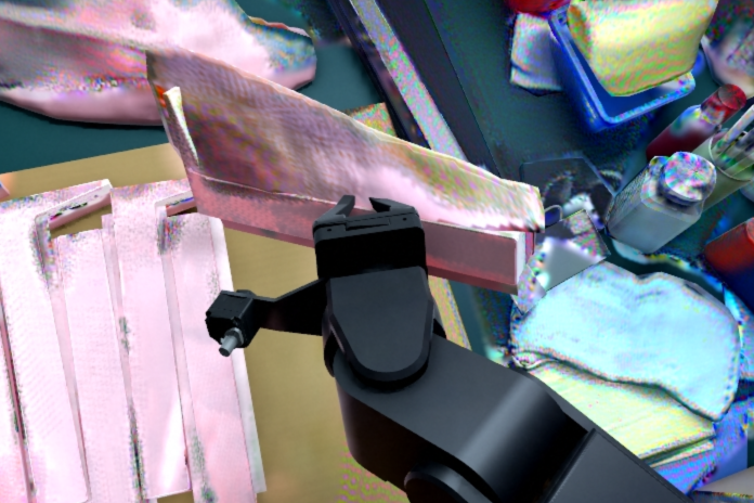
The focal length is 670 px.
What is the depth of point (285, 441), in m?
0.60
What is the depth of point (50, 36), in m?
0.75
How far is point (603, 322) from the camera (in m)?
0.73
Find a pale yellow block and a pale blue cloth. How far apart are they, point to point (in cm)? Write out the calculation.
Pale yellow block: pixel (649, 28), depth ≈ 79.2 cm
Pale blue cloth: pixel (635, 331), depth ≈ 73.2 cm
Difference across the image ≈ 35.5 cm
Depth difference = 79.2 - 73.2 = 6.0 cm
Distance = √(difference across the image² + depth difference²) = √(35.5² + 6.0²) = 36.0 cm
